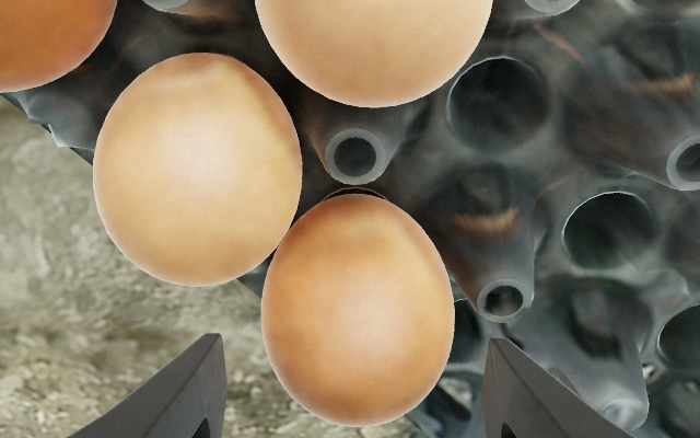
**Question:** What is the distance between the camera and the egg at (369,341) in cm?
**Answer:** ~11.0 cm

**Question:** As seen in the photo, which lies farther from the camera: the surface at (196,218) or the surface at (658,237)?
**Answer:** the surface at (658,237)

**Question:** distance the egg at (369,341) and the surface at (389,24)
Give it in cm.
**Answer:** ~5.4 cm

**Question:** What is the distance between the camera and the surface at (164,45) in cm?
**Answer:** ~13.4 cm

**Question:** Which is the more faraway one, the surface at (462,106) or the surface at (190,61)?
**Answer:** the surface at (462,106)

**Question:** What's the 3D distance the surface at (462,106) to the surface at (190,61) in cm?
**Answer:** ~7.7 cm

